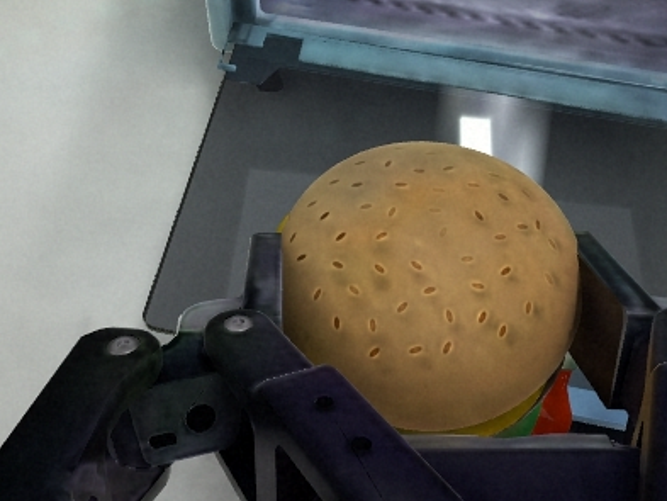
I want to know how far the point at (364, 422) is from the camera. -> Around 9.1 cm.
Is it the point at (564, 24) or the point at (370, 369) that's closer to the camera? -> Pretty sure it's the point at (370, 369).
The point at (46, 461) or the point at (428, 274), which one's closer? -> That would be the point at (46, 461).
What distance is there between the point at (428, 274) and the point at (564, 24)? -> The distance is about 23.4 cm.
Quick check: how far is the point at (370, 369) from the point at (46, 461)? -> Approximately 6.6 cm.
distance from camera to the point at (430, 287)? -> Looks like 14.1 cm.
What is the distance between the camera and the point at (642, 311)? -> 13.4 cm.
